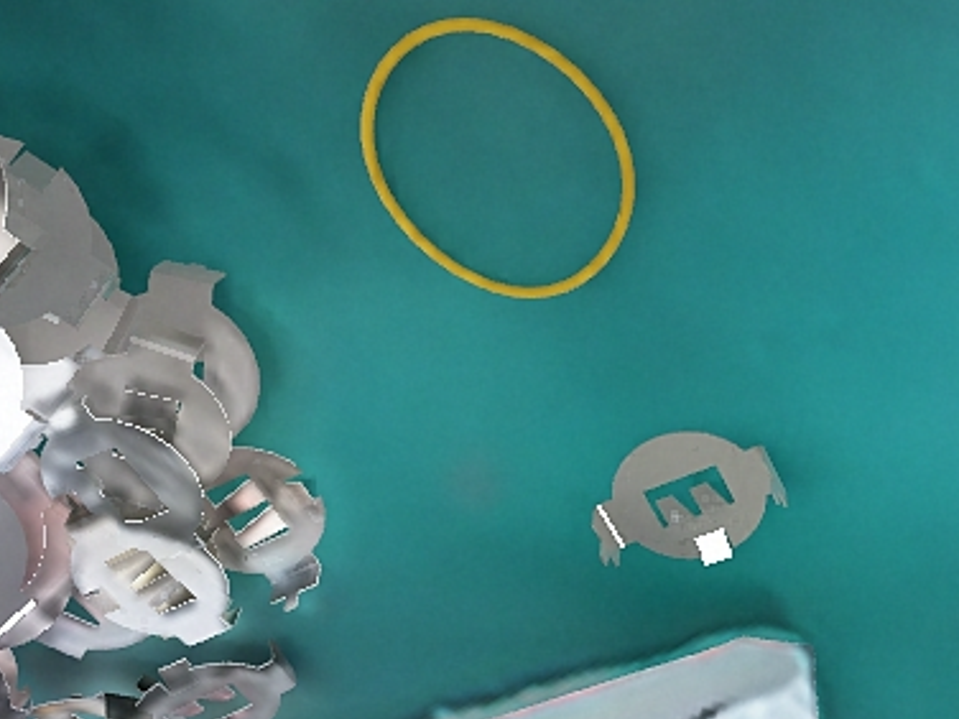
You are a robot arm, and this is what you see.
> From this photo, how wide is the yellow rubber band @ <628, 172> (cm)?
Looks like 2.9 cm.
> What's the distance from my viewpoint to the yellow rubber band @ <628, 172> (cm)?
13.4 cm or so.
